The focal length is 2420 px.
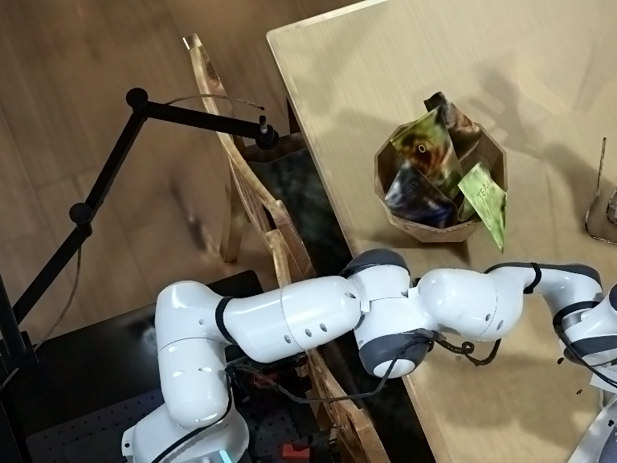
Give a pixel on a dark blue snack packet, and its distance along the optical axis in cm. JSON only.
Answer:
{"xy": [419, 208], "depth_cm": 444.8}

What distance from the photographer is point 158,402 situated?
4351mm

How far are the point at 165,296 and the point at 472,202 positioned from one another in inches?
28.48

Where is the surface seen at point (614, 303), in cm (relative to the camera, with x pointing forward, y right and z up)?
(405.5, 51.5, -12.1)

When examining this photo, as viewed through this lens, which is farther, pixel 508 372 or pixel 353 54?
pixel 353 54

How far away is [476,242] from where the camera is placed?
4.597 meters

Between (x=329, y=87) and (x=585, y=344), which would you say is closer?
(x=585, y=344)

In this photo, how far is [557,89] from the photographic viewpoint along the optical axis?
4.758m

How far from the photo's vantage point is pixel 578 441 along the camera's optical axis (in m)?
4.380

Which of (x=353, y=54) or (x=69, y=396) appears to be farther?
(x=353, y=54)

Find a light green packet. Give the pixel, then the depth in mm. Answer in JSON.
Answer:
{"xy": [475, 193], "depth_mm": 4459}

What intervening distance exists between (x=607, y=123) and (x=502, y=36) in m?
0.289

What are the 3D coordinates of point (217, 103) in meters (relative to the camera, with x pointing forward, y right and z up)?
(4.930, -0.186, 0.262)

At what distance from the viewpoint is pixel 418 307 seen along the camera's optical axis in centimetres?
391.3

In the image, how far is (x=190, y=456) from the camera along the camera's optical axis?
13.693 feet

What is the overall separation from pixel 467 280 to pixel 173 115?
31.49 inches

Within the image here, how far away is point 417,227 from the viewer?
4.490 m

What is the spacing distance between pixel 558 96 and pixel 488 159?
23.9 centimetres

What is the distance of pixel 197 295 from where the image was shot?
13.056ft
